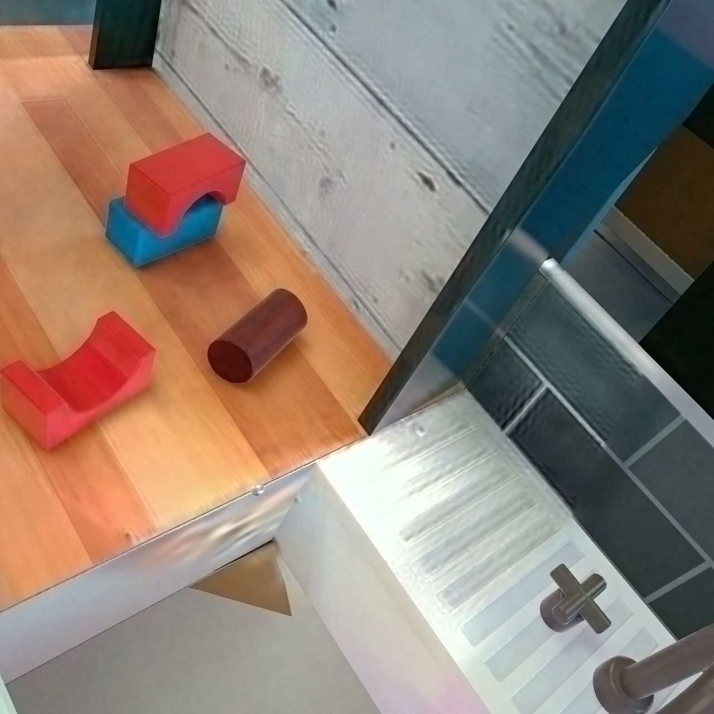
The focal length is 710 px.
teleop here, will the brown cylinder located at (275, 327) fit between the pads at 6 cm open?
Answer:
yes
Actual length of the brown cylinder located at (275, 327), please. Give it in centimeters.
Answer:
6.1 cm
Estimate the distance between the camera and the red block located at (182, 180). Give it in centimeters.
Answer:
37.0 cm
